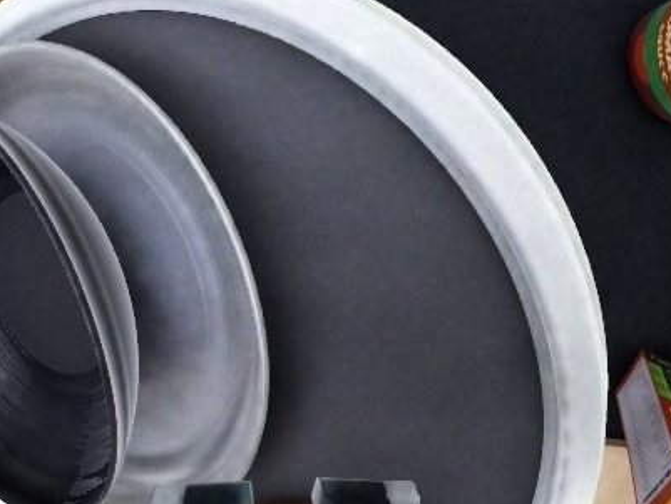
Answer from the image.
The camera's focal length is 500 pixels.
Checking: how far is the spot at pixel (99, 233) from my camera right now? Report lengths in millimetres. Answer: around 111 mm
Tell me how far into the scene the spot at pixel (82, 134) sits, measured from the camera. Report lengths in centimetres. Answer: around 13.3 cm
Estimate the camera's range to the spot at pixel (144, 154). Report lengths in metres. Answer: around 0.128 m
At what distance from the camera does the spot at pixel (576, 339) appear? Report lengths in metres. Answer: around 0.097 m
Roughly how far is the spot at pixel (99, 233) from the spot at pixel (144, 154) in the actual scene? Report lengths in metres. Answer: around 0.028 m
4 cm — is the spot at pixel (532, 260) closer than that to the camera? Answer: no
